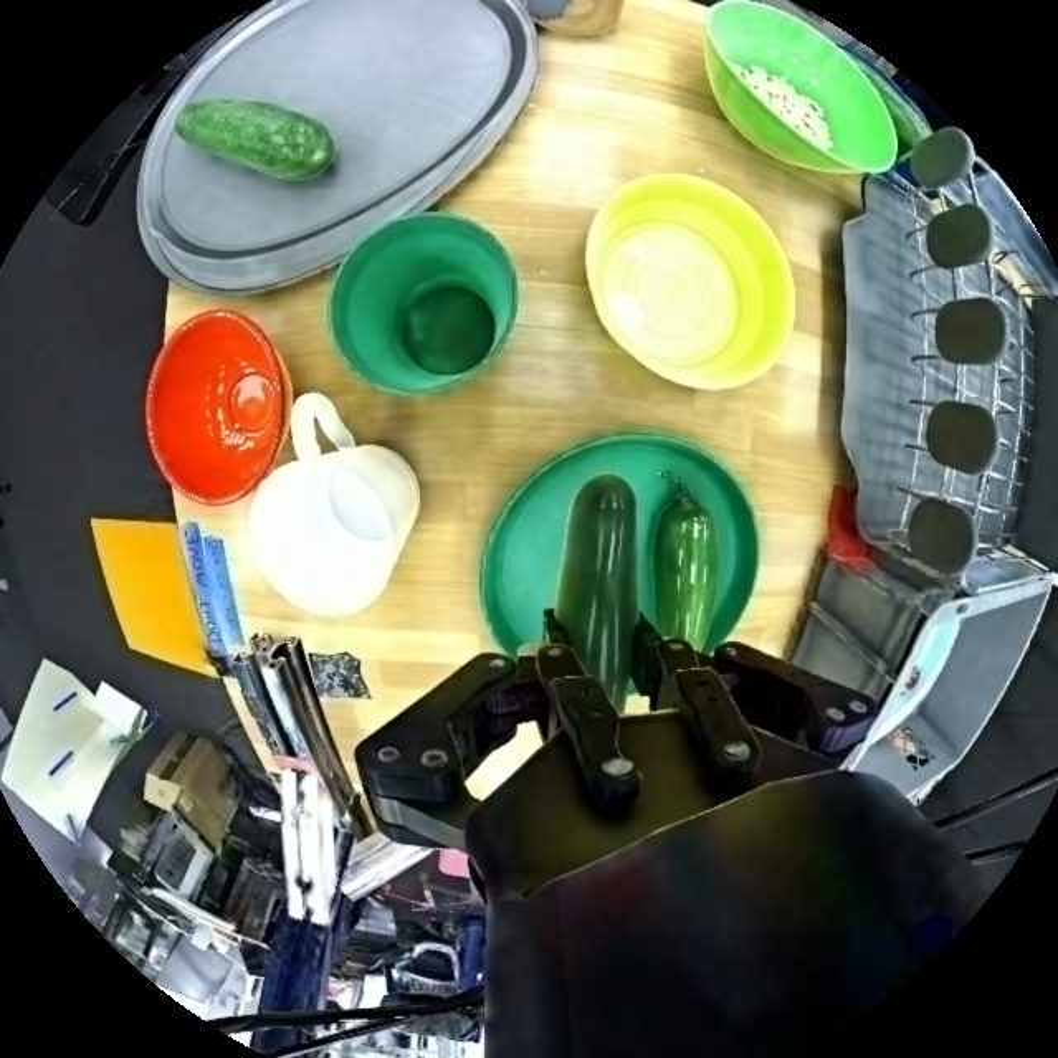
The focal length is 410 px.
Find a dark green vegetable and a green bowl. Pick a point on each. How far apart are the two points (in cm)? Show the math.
Dark green vegetable: pixel (594, 539), depth ≈ 13.6 cm
Green bowl: pixel (752, 128), depth ≈ 13.5 cm
Difference across the image ≈ 28.0 cm
Depth difference = 13.6 − 13.5 = 0.1 cm
Total distance = √(difference across the image² + depth difference²) = √(28.0² + 0.1²) = 28.0 cm
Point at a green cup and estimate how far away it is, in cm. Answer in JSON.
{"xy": [424, 334], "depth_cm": 20.7}
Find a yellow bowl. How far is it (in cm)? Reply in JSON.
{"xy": [724, 313], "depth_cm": 20.9}
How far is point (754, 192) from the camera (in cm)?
18.0
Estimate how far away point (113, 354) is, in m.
0.770
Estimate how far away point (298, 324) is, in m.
0.200
